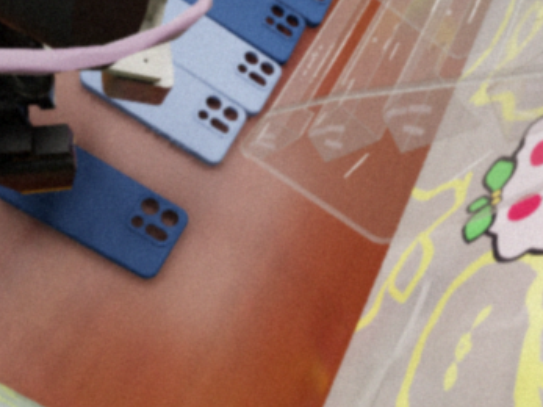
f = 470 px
Q1. Tell me the distance from the viewpoint to point 268,302.
A1. About 434 mm

Q2. What's the z-distance of point 280,293 from the camera?
A2. About 442 mm

Q3. What depth would a depth sensor at the camera report for the light blue phone case @ 188,129?
A3. About 459 mm

